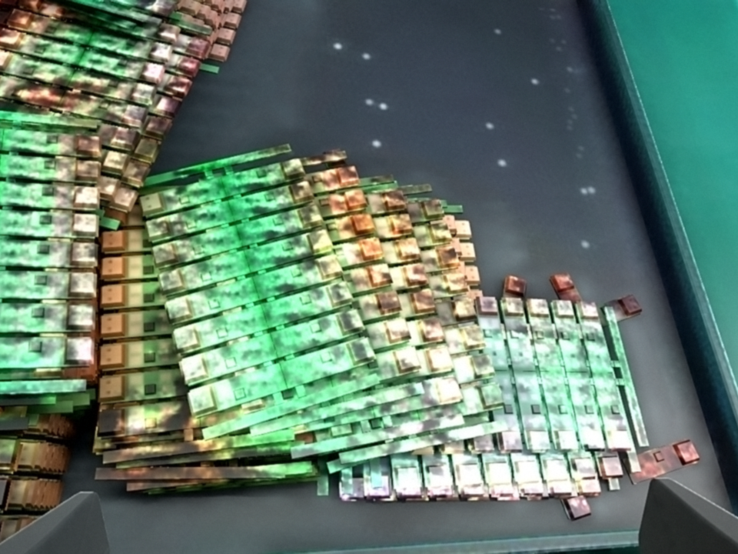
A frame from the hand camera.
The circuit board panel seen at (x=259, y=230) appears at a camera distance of 264 millimeters.
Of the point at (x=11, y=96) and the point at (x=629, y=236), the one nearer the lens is the point at (x=11, y=96).
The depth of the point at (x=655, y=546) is 107 millimeters.
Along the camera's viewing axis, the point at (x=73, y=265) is 228 millimeters out.
